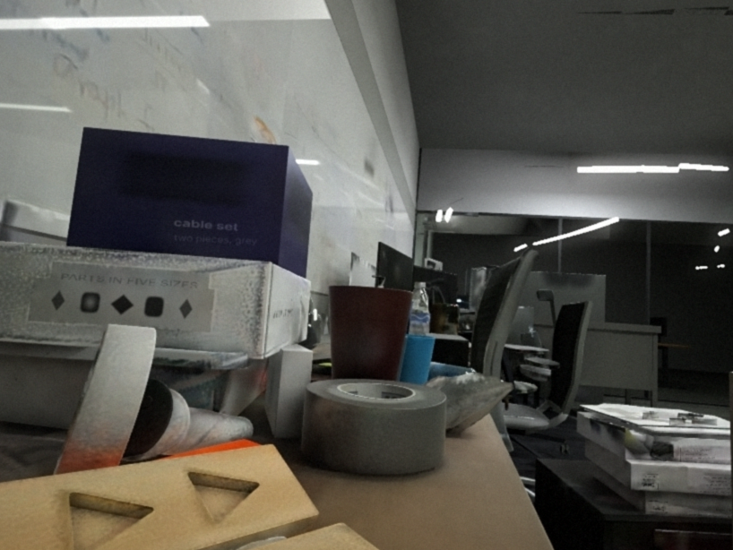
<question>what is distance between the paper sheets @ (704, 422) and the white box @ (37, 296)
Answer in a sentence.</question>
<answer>My estimate is 1176 mm.</answer>
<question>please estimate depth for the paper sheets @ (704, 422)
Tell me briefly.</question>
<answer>898 mm or so.</answer>
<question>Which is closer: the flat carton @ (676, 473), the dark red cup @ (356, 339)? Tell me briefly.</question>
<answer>The dark red cup, it seems.</answer>
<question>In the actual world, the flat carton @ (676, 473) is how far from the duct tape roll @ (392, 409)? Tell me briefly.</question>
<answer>Straight line: 842 mm.</answer>
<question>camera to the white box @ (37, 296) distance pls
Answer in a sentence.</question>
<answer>The white box @ (37, 296) sits about 341 mm away.</answer>
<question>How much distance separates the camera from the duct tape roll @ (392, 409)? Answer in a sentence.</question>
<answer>It's roughly 295 mm from the lens.</answer>
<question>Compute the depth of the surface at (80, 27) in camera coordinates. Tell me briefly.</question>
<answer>Approximately 692 mm.</answer>
